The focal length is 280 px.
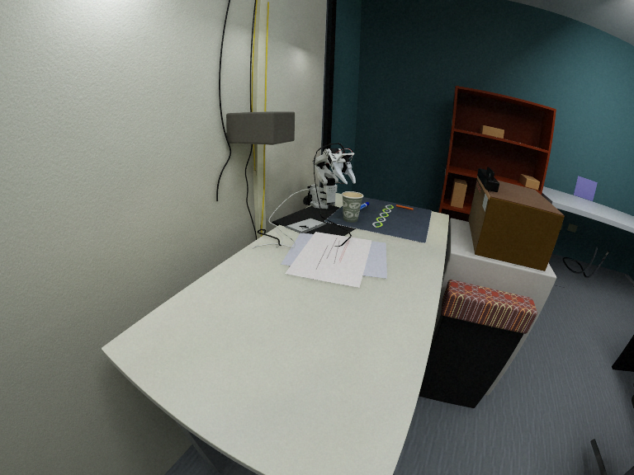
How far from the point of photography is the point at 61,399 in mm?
380

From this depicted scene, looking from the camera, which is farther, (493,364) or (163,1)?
(493,364)

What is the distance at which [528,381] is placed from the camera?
43.12 inches

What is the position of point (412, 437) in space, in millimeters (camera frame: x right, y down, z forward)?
(399, 839, 928)

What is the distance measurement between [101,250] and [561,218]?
1321mm

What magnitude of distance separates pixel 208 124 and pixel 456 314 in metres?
1.004

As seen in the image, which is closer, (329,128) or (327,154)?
(327,154)

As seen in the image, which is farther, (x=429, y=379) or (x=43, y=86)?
(x=429, y=379)

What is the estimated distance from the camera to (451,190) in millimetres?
2575

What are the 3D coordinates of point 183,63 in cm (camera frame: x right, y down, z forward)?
(-33.2, -43.4, 55.4)

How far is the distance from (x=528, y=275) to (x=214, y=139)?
3.738 ft

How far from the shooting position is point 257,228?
103.0 centimetres

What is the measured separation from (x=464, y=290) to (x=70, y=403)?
1.219 m

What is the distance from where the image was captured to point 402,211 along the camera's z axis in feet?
3.934

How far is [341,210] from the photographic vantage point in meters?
1.172

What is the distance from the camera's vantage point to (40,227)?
1.126 feet

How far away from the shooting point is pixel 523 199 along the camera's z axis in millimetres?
829

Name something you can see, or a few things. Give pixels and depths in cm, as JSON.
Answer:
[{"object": "pale lavender paper sheet", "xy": [376, 249], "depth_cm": 86.6}, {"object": "dark grey mat", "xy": [391, 216], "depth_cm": 113.6}, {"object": "white printed paper sheet", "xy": [340, 262], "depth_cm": 78.6}]
